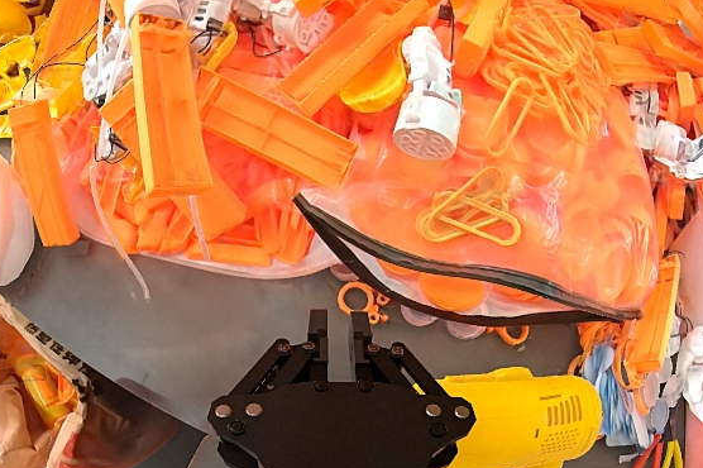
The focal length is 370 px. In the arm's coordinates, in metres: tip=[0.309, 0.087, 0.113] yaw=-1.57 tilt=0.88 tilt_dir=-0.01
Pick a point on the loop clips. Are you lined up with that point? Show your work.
Loop clips: at (439, 213)
Spot straight below the gripper: (328, 336)
Offset right in the picture ≈ 0.054 m
Offset up in the picture ≈ 0.057 m
Picture right, in the arm's axes = (cos(yaw), sin(yaw)) = (cos(-1.57), sin(-1.57)) = (0.001, -1.000)
Picture up, in the arm's axes = (-sin(yaw), cos(yaw)) = (1.000, 0.001)
Move = offset right · picture right + offset up · picture up = 0.054 · (0.001, -1.000) + 0.057 · (1.000, 0.001) = (0.057, -0.054) m
Goal = tip + move = (0.309, 0.087) + (0.057, -0.054) = (0.366, 0.033) m
Distance to move = √(0.057² + (-0.054)²) = 0.079 m
Lined up (within 0.02 m)? 0.079 ≥ 0.02, so no
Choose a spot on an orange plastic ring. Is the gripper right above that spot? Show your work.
Orange plastic ring: at (378, 313)
Spot straight below the gripper: (328, 336)
Offset right in the picture ≈ 0.032 m
Offset up in the picture ≈ 0.016 m
Picture right, in the arm's axes = (cos(yaw), sin(yaw)) = (cos(-1.57), sin(-1.57)) = (0.001, -1.000)
Picture up, in the arm's axes = (-sin(yaw), cos(yaw)) = (1.000, 0.001)
Move = offset right · picture right + offset up · picture up = 0.032 · (0.001, -1.000) + 0.016 · (1.000, 0.001) = (0.016, -0.032) m
Goal = tip + move = (0.309, 0.087) + (0.016, -0.032) = (0.325, 0.055) m
Distance to move = √(0.016² + (-0.032)²) = 0.036 m
Lined up (within 0.02 m)? 0.036 ≥ 0.02, so no
